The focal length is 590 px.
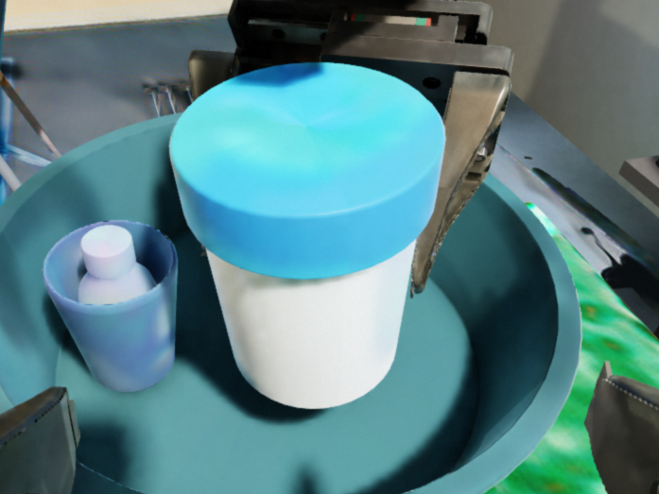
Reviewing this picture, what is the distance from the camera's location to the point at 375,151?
0.575 ft

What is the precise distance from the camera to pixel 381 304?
200 mm

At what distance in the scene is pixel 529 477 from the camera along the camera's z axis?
0.879ft

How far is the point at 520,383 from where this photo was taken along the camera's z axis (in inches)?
9.82

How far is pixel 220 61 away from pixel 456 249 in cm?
17.3

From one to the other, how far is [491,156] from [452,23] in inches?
2.26

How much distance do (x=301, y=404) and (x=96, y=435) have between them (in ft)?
0.333

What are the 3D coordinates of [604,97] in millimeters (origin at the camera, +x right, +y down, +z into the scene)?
(687, -372, 1567)

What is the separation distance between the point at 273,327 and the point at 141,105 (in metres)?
1.695

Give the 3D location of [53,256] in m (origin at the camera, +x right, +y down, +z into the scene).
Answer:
(-0.119, 0.004, 0.247)

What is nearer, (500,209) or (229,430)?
(229,430)

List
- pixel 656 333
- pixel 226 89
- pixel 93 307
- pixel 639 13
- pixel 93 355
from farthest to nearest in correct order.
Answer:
pixel 639 13 → pixel 656 333 → pixel 93 355 → pixel 93 307 → pixel 226 89

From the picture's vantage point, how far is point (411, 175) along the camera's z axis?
0.167m

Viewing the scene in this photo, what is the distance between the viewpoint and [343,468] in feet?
0.847

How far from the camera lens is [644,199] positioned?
1.490 meters

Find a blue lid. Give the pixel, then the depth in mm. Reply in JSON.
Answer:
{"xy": [344, 194], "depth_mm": 161}

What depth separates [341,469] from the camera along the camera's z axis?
0.844 feet

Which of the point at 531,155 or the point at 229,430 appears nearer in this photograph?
the point at 229,430
